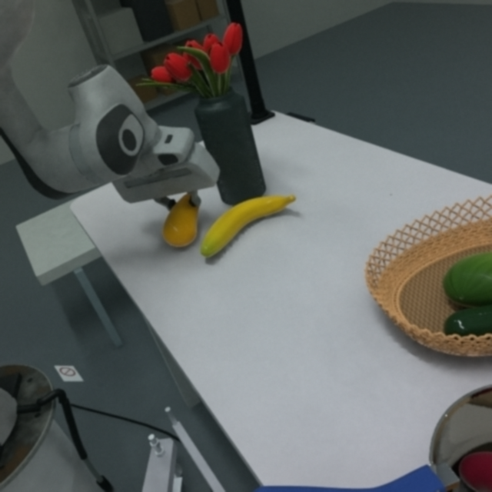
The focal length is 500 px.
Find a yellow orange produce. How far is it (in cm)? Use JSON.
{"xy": [184, 216], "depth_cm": 89.1}
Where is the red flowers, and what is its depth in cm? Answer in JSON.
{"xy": [214, 59], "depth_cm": 78.8}
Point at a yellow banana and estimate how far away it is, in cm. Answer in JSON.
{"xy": [214, 244], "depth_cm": 82.6}
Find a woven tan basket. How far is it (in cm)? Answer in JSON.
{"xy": [428, 314], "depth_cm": 63.0}
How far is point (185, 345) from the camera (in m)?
0.694
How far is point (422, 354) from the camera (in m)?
0.588
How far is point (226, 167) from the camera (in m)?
0.918
